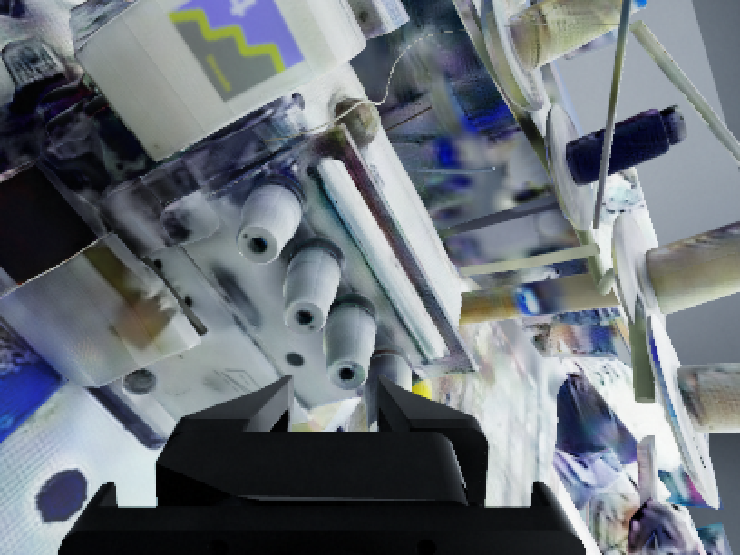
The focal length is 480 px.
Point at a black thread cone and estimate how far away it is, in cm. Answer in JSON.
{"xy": [626, 149], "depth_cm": 48.1}
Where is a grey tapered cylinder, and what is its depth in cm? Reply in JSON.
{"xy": [358, 332], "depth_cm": 20.9}
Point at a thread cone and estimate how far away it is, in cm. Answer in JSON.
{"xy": [728, 392], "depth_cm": 33.3}
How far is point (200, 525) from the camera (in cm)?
9.3
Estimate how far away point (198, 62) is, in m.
0.162
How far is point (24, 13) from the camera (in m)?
0.229
